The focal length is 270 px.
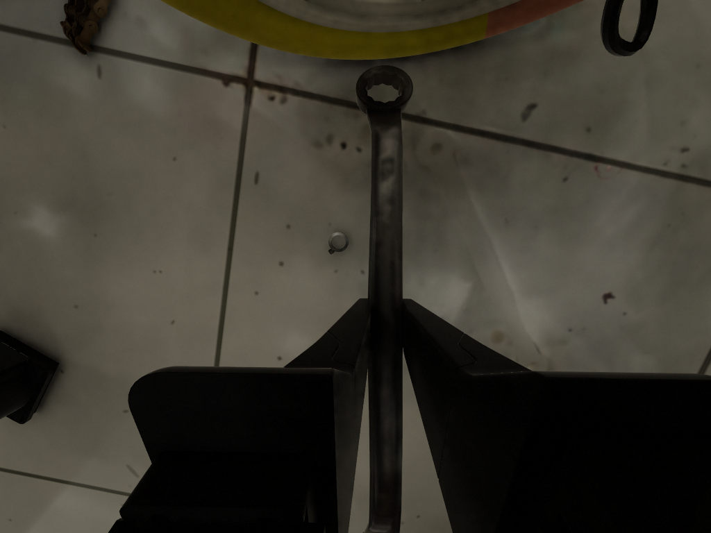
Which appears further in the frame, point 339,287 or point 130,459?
point 130,459

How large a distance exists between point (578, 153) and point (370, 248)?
0.197 metres

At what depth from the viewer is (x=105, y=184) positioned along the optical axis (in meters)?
0.209

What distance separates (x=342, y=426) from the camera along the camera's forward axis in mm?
46

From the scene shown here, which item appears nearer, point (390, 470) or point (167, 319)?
point (390, 470)

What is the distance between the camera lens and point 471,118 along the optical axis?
0.193 metres

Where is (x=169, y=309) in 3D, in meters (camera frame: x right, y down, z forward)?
(-0.158, 0.037, 0.227)

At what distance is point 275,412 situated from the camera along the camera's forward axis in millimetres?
38

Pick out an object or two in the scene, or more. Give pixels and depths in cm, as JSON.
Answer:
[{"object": "rusty brown chain", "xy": [76, 12], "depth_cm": 17.9}, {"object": "metal wrench", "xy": [381, 284], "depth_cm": 10.0}]

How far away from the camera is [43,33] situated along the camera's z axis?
0.622 feet

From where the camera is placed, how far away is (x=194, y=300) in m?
0.225

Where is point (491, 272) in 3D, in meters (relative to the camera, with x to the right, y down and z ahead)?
(0.108, 0.005, 0.214)

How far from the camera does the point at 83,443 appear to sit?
0.256 metres

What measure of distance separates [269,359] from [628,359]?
0.998ft

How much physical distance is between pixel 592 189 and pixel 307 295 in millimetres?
232

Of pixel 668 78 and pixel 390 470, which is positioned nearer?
pixel 390 470

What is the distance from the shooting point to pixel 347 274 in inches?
8.55

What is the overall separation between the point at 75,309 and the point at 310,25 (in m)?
0.285
